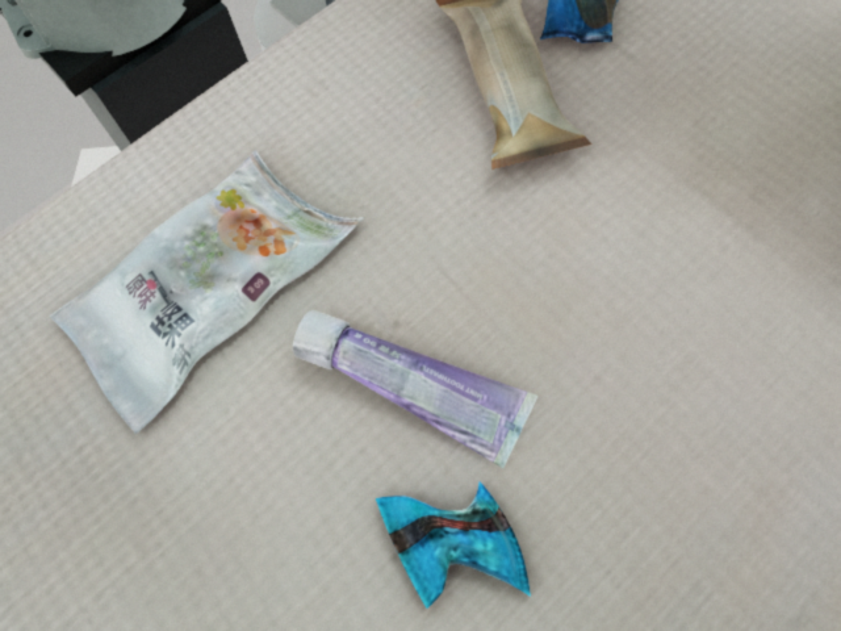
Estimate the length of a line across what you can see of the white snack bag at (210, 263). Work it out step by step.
True size ~ 19.4 cm
Edge pixels: (93, 374), (289, 190)
Size in the image = sqrt((289 - 93)**2 + (374 - 190)**2) = 269 px
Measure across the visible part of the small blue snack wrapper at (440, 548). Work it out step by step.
True size ~ 7.2 cm
Edge pixels: (398, 555), (516, 537)
Size in the image = sqrt((516 - 398)**2 + (555 - 537)**2) = 119 px
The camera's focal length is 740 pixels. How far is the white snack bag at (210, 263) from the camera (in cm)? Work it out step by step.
Distance = focal length * true size / size in the image = 740 * 19.4 / 269 = 53.4 cm
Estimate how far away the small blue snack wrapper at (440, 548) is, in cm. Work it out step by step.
Distance = focal length * true size / size in the image = 740 * 7.2 / 119 = 44.8 cm
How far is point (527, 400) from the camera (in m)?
0.49
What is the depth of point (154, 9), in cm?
62.5
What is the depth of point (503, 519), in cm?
45.1
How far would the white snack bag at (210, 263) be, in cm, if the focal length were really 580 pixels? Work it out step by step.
Distance = focal length * true size / size in the image = 580 * 19.4 / 269 = 41.8 cm
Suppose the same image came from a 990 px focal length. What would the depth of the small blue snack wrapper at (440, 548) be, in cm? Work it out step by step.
Distance = focal length * true size / size in the image = 990 * 7.2 / 119 = 59.9 cm
